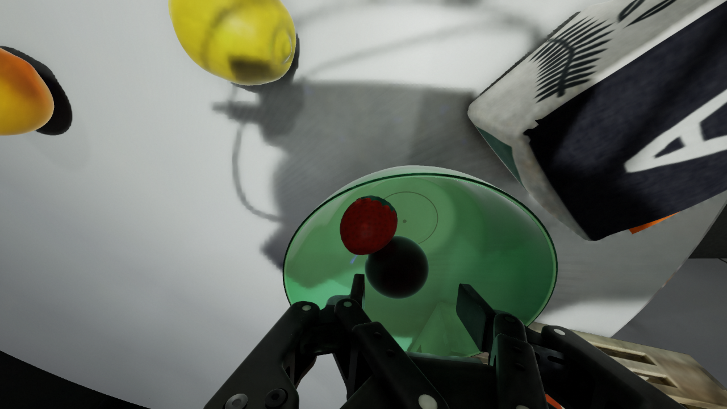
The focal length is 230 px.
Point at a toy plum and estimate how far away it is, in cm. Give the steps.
Pixel: (406, 260)
Edge pixels: (373, 288), (423, 250)
Size in the image = sqrt((423 - 373)**2 + (288 - 250)**2) = 63 px
Actual size ~ 5.0 cm
Distance = focal length * actual size / size in the image = 230 * 5.0 / 63 = 18.3 cm
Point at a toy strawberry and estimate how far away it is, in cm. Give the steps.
Pixel: (376, 221)
Edge pixels: (345, 247), (390, 203)
Size in the image = sqrt((390 - 345)**2 + (247 - 203)**2) = 63 px
Actual size ~ 4.7 cm
Distance = focal length * actual size / size in the image = 230 * 4.7 / 63 = 17.2 cm
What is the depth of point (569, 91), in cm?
8.6
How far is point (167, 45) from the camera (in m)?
0.156
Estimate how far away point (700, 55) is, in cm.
7.4
